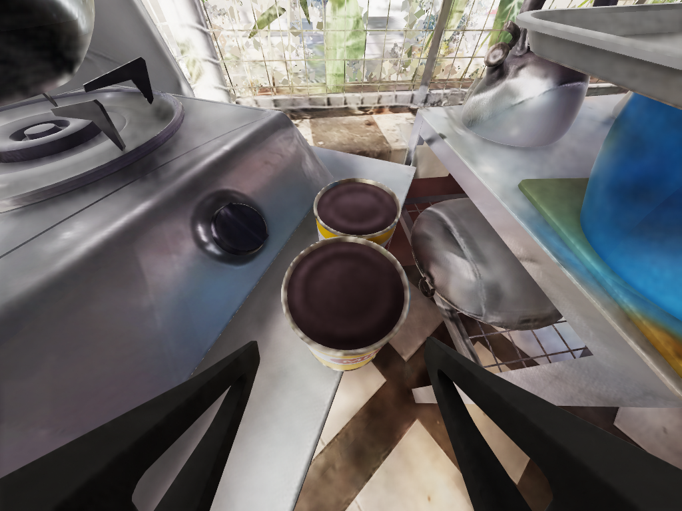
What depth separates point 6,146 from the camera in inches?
6.36

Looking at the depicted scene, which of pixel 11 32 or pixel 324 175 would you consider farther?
pixel 324 175

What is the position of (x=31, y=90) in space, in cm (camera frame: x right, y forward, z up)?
(-22.6, 14.4, 12.0)

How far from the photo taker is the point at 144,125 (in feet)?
0.662

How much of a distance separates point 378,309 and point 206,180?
16.3cm

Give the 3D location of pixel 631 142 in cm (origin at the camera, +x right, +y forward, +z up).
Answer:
(23.9, 16.3, 9.3)

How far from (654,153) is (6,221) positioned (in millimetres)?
450

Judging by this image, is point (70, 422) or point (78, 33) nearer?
point (70, 422)

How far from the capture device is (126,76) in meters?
0.209

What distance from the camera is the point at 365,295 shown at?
11.4cm

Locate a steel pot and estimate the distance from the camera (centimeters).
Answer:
(424, 293), 38.7 centimeters

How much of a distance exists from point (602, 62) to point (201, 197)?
0.275m

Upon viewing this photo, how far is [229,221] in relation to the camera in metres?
0.152

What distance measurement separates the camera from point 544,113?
1.038ft

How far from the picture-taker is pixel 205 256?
0.491 feet

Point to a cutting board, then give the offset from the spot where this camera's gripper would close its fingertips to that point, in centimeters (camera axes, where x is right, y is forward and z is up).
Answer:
(660, 329), offset (27.2, 6.2, -1.3)

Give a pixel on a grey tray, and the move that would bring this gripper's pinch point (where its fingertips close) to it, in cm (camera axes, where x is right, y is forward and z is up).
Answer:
(617,46), offset (14.3, -0.3, 15.8)

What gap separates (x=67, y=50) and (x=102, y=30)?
32.6 centimetres

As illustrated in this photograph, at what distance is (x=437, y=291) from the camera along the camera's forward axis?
39.7cm

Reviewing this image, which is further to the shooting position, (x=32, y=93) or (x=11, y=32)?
(x=32, y=93)
